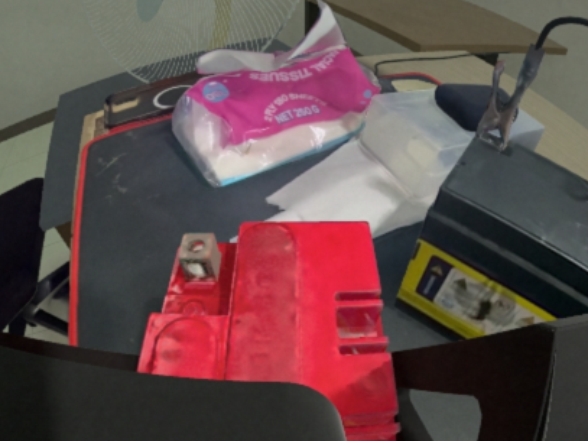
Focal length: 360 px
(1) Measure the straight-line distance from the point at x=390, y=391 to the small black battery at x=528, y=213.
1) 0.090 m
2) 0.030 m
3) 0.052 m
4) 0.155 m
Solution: 1)
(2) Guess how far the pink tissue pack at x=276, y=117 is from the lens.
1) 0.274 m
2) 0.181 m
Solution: 1)
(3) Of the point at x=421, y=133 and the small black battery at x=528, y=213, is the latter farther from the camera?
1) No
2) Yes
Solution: 1)
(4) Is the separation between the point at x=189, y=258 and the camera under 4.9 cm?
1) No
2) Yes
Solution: 1)
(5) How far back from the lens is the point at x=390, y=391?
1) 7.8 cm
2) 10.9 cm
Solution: 1)
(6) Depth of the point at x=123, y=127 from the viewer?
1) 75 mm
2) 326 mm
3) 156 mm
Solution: 2)
